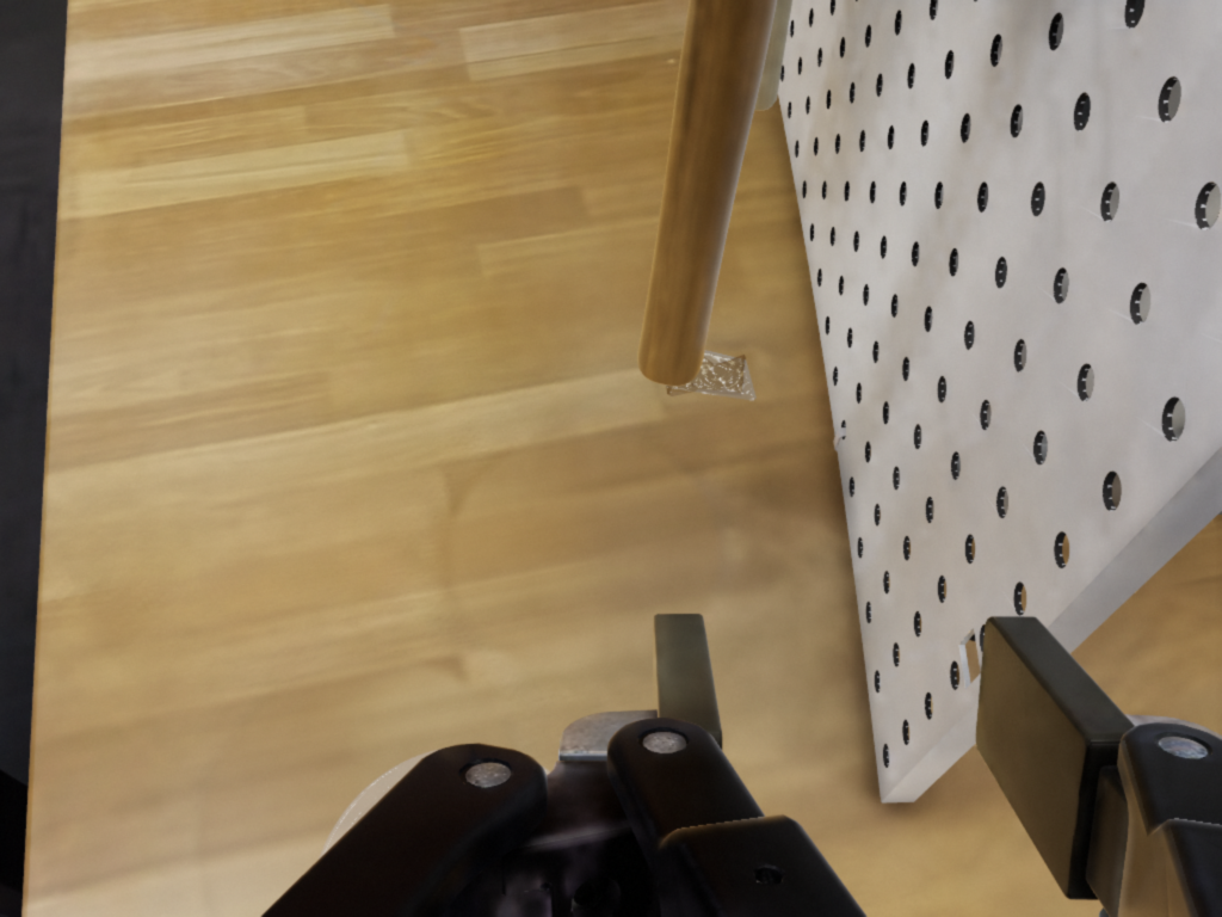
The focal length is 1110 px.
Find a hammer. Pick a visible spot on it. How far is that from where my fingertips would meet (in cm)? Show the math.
Where the fingertips would meet: at (839, 672), depth ≈ 16.6 cm
Hammer: at (736, 26), depth ≈ 25.0 cm
Ahead = object depth − fingertip depth = 25.0 − 16.6 = 8.4 cm
Right of the fingertips ≈ -0.6 cm
Down from the fingertips ≈ -12.9 cm
Straight-line distance = √(ahead² + right² + down²) = √(8.4² + (-0.6)² + (-12.9)²) = 15.4 cm
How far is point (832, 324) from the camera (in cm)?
44.7
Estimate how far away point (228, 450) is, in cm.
44.0
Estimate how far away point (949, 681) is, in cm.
30.3
